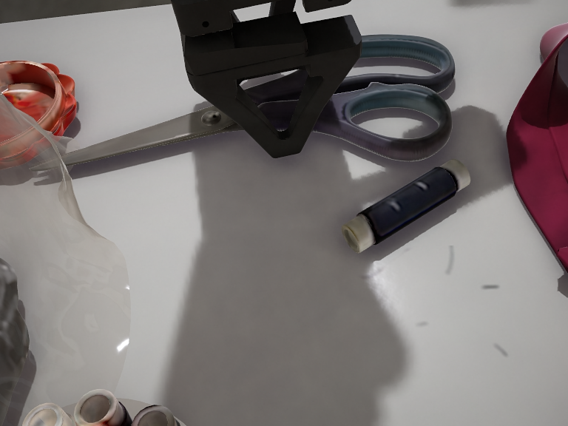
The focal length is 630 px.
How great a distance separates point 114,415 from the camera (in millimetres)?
181

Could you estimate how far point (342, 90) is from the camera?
32.3 centimetres

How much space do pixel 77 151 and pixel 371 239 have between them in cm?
15.7

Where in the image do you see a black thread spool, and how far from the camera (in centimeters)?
[412,209], 26.5 centimeters

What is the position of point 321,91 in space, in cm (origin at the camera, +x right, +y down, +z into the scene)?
(1.5, -5.0, 26.0)

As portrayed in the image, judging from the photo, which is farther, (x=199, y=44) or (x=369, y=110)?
(x=369, y=110)

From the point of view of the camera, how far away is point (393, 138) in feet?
0.959

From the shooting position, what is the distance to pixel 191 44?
0.747ft

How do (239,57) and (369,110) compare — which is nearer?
(239,57)

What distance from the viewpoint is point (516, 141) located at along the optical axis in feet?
0.939

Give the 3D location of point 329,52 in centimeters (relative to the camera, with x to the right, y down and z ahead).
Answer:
(1.7, -6.0, 23.5)

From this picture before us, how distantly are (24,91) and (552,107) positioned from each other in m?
0.282

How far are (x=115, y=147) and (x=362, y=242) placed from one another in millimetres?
137

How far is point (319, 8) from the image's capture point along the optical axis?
224mm

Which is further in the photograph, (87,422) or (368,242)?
(368,242)

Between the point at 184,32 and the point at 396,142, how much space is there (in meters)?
0.115

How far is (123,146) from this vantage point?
12.39 inches

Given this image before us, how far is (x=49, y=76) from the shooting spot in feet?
1.131
